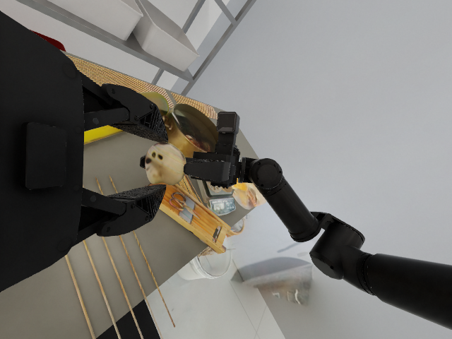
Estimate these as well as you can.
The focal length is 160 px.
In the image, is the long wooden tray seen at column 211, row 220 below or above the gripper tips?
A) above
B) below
B
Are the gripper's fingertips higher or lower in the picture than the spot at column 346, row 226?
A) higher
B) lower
A
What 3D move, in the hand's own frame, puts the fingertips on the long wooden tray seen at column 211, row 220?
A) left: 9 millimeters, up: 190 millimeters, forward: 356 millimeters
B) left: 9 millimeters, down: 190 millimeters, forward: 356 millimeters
B
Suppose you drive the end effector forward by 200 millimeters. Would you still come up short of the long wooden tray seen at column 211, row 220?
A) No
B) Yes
B
